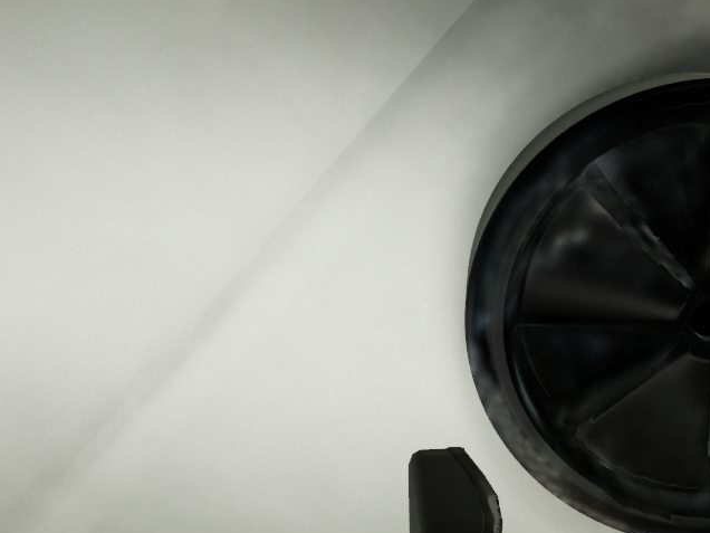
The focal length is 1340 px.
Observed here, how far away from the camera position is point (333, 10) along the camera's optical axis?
257 millimetres

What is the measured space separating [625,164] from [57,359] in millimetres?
121

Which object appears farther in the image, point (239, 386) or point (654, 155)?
point (239, 386)

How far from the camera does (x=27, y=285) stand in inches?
10.72

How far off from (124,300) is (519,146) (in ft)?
0.280

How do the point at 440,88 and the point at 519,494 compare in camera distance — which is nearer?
the point at 440,88

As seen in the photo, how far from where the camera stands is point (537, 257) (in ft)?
0.812

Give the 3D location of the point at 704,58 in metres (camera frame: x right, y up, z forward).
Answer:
(0.067, 0.040, 0.257)

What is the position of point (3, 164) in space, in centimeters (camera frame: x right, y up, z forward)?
(-6.9, 2.0, 26.5)

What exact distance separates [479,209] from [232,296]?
53 mm

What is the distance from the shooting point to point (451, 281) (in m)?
0.270

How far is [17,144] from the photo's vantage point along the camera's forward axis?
10.40 inches

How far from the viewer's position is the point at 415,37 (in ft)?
0.847

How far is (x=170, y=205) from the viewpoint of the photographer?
26.8cm

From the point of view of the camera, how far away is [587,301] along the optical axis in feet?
0.809

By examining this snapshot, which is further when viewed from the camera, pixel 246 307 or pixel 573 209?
pixel 246 307

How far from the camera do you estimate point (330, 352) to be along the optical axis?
275 mm

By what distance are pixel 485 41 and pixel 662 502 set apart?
94 mm

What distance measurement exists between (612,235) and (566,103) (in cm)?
3.1

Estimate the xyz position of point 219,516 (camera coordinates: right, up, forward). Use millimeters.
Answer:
(-29, -53, 285)
